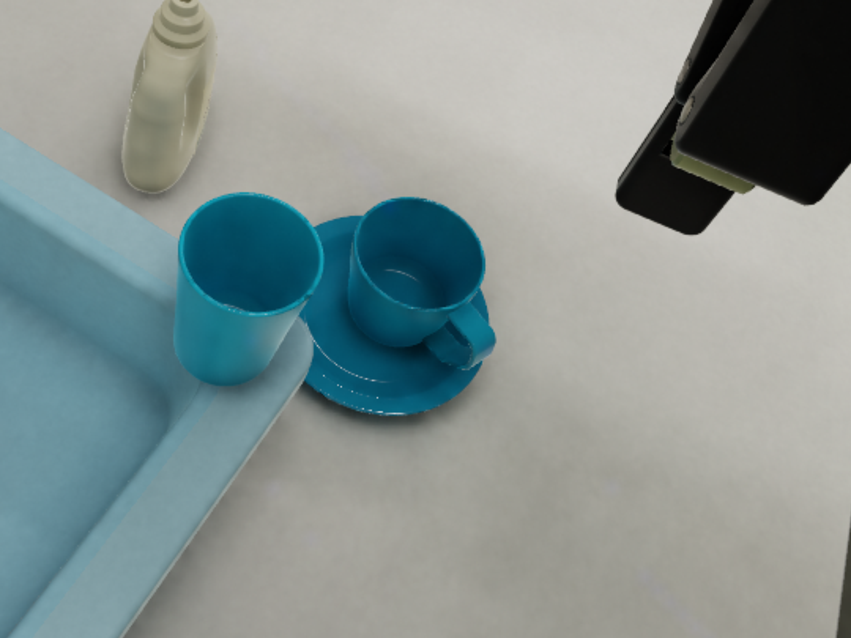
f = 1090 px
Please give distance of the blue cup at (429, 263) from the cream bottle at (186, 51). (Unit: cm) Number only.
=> 13.7
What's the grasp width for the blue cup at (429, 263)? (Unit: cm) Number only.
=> 5.4
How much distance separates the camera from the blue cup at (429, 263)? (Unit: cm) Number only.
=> 48.1
